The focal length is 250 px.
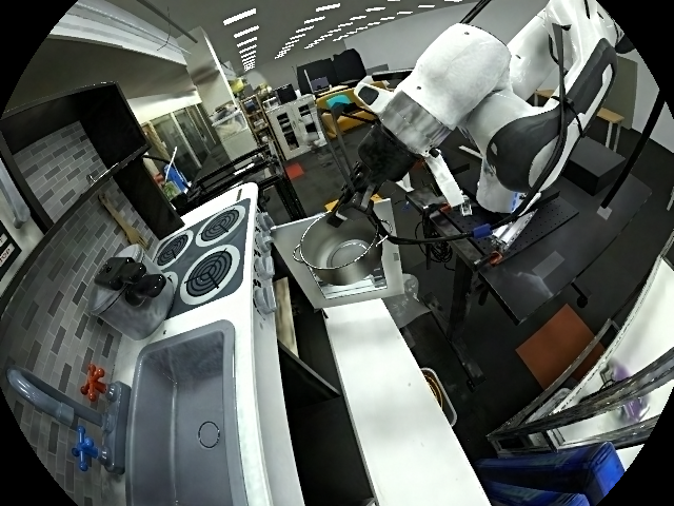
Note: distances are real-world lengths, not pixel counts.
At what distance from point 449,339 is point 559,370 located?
0.917 m

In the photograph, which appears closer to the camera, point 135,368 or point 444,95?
point 444,95

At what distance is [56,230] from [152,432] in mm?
267

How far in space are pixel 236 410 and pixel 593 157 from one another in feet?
4.409

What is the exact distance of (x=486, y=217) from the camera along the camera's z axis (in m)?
0.660

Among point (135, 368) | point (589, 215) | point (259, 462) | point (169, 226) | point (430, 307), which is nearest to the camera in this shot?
point (259, 462)

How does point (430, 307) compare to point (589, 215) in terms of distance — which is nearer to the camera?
point (589, 215)

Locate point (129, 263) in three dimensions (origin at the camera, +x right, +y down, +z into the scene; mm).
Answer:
(-259, 12, 235)

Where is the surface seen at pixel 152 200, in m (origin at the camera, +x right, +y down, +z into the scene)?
(-0.412, -0.116, 0.442)

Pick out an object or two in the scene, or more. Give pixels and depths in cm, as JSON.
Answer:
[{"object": "grey pot", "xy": [146, 294], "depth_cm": 22.1}, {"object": "silver metal pot", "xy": [361, 251], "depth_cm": 39.4}, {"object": "wooden spatula", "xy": [135, 237], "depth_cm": 40.7}, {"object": "hob knob", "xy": [268, 271], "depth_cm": 38.7}]

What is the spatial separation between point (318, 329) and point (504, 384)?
1.277m

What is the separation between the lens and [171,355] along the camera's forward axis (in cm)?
26.3

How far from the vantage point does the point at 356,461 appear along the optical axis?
1.435ft

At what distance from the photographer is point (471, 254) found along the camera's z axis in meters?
0.604

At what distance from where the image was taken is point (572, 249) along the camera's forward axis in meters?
0.489

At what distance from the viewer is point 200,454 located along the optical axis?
0.644 ft

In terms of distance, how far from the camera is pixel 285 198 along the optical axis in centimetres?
67.5

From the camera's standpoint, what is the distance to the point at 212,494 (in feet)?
0.516
